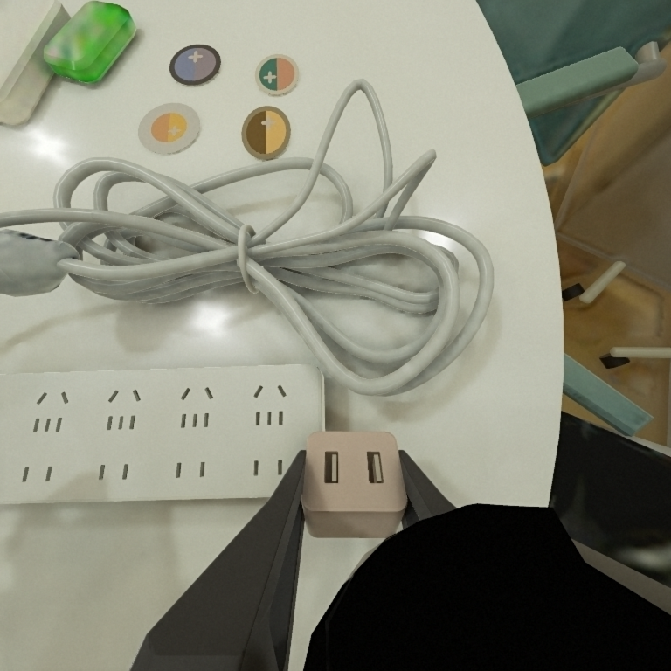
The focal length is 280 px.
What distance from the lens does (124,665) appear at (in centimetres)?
15.4

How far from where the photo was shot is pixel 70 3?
0.946 feet

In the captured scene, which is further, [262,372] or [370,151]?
[370,151]

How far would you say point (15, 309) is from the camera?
8.13 inches

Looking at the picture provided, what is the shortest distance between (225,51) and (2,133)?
21.3 centimetres

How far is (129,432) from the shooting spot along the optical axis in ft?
0.50

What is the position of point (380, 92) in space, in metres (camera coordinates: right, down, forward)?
(0.040, -0.217, 0.250)

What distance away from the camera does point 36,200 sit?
23.0 centimetres

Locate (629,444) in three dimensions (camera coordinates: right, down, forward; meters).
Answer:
(0.270, 0.100, 0.256)

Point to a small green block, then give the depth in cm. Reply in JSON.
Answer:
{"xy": [100, 38], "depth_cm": 24.9}

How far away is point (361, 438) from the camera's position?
0.12 metres

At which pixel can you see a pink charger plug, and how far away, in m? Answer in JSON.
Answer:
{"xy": [368, 486], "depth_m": 0.107}

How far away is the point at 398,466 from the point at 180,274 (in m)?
0.16

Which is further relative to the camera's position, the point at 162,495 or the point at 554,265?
the point at 554,265

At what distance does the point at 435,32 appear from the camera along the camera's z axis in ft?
0.87

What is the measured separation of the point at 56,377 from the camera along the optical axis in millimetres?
161

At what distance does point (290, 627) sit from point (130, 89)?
0.40 meters

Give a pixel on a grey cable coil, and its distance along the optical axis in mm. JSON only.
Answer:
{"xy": [110, 279], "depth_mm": 151}

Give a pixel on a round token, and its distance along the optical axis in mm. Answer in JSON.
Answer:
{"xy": [161, 137], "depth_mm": 241}

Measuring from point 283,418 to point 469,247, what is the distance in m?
0.15
